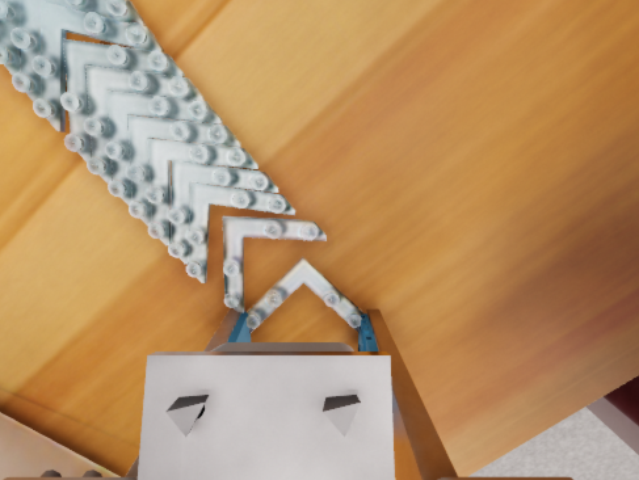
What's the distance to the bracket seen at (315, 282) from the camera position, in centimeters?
13.0 centimeters or so.
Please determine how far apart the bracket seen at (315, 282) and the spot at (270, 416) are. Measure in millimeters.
Estimated: 97 millimeters.
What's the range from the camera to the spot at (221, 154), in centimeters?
11.6 centimeters.
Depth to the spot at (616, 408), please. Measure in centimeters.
It's 21.5 centimeters away.
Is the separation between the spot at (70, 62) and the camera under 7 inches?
Yes
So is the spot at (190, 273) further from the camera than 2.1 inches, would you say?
Yes
